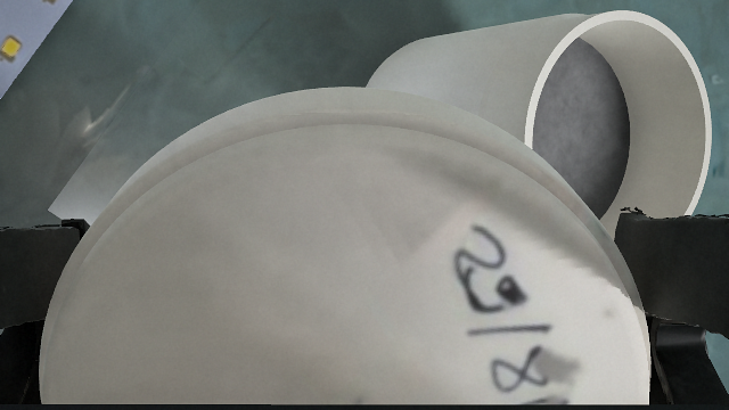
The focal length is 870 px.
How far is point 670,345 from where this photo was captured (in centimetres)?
9.1

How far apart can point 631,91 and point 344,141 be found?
14.7 centimetres

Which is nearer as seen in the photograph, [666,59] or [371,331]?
[371,331]

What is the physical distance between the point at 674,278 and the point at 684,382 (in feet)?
0.05

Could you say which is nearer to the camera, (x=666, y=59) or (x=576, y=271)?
(x=576, y=271)

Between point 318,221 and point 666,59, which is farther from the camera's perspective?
point 666,59

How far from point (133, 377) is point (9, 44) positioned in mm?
124

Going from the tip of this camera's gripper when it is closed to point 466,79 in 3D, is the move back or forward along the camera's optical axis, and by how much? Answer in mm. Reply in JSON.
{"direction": "forward", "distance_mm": 82}

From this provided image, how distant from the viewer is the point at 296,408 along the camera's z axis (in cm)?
2.1

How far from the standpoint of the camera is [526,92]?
0.549 feet

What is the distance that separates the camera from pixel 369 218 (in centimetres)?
7.7

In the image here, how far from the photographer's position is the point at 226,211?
0.250 ft

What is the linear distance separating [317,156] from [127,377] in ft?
0.09

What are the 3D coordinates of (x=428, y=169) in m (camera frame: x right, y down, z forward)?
(0.006, -0.003, 0.075)

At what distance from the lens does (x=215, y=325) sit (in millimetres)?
80

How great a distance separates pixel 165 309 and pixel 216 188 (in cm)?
1.3

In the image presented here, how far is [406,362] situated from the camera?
8.2 cm

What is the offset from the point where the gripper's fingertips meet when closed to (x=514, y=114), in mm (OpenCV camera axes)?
(31, -26, 66)

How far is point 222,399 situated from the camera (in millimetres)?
83

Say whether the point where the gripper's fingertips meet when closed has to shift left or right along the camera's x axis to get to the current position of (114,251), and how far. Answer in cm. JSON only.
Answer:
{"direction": "left", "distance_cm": 2.0}

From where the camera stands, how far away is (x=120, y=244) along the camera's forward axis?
77 mm

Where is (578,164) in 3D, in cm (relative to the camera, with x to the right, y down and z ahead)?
(5.0, -1.0, 20.4)

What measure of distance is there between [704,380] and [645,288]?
0.01 meters

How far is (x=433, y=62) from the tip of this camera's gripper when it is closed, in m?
0.11

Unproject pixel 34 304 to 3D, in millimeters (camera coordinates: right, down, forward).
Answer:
(-32, 10, 85)
